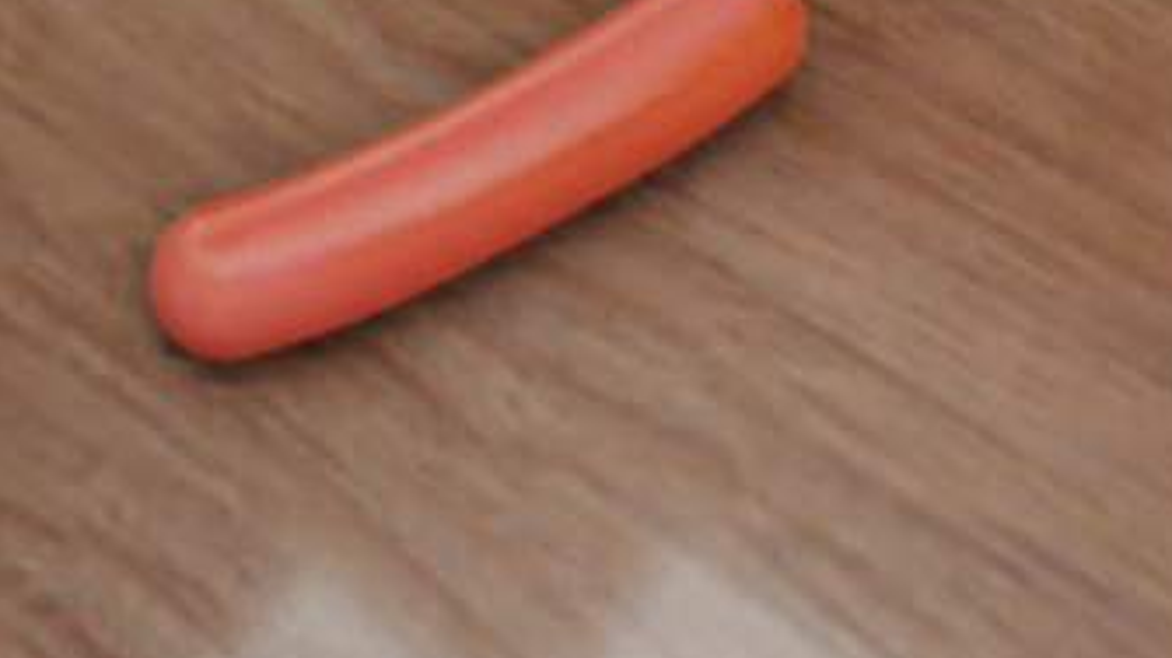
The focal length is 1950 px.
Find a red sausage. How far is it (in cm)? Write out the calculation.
Position in the image: (610, 89)
Endpoints: (161, 324), (800, 2)
Span in the image = sqrt((800 - 161)^2 + (324 - 2)^2) = 716 px
Physical span: about 11.3 cm
Depth = focal length * physical span / span in the image = 1950 * 11.3 / 716 = 30.8 cm
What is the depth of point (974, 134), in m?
0.324
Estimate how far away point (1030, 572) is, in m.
0.288
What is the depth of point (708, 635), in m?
0.287
